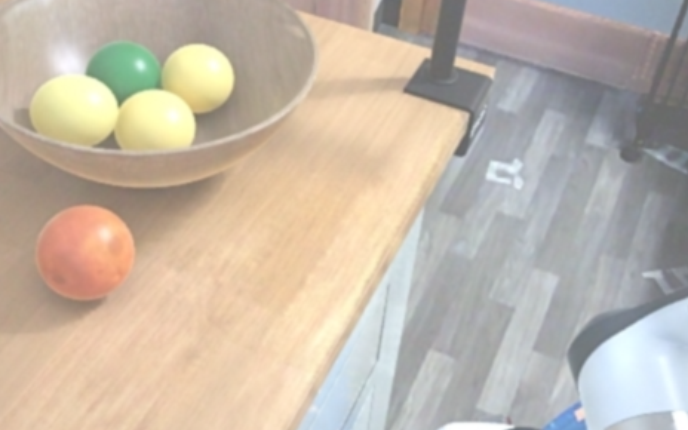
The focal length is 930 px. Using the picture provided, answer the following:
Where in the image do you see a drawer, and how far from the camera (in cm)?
(349, 387), 94.1 cm

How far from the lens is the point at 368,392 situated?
1.051m

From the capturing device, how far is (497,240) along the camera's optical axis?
7.451 ft

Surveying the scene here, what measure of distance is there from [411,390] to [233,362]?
1178 millimetres

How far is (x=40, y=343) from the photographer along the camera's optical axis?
78.0 centimetres

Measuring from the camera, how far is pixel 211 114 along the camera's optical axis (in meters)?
1.012

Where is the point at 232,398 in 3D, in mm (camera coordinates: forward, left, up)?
(753, 91, -148)

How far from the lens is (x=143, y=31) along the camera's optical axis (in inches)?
40.94

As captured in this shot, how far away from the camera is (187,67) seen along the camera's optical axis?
3.130 ft

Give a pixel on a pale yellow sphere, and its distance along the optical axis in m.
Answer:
(196, 64), 0.955 m

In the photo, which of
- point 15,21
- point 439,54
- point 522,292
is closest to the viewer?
point 15,21

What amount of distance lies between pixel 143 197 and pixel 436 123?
0.344 meters

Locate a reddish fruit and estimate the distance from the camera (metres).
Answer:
(97, 252), 0.770 metres

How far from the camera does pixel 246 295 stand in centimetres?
83.8

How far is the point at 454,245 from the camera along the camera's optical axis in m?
2.247

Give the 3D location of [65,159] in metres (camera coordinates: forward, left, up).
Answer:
(0.807, 0.241, 0.048)

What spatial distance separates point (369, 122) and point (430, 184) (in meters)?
0.114

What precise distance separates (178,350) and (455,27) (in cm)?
50.5

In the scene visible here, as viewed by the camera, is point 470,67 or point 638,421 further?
point 470,67

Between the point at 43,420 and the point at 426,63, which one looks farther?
the point at 426,63
